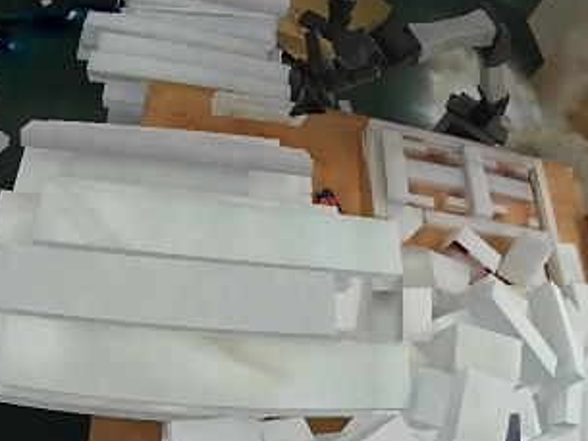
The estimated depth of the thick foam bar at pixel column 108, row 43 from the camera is 1129mm.
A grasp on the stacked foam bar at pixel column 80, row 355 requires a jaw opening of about 83mm.
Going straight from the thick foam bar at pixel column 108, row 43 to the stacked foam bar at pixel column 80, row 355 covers 854mm.
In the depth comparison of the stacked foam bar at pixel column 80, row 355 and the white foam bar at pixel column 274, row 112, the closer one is the stacked foam bar.
